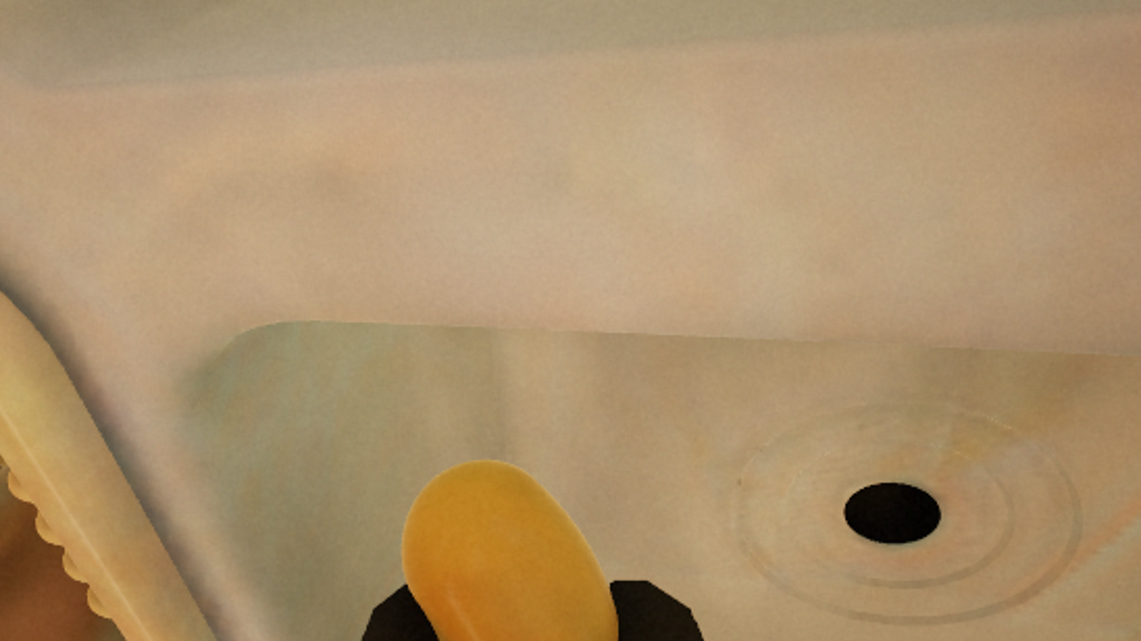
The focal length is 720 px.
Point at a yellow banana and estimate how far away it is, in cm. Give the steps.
Location: (554, 600)
Opposite edges: (403, 575), (603, 575)
Size in pixels = 603 - 403 = 200 px
Physical size ~ 2.6 cm
Depth = focal length * physical size / size in pixels = 720 * 2.6 / 200 = 9.4 cm
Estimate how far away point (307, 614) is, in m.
0.12
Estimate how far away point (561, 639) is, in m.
0.09
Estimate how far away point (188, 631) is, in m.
0.11
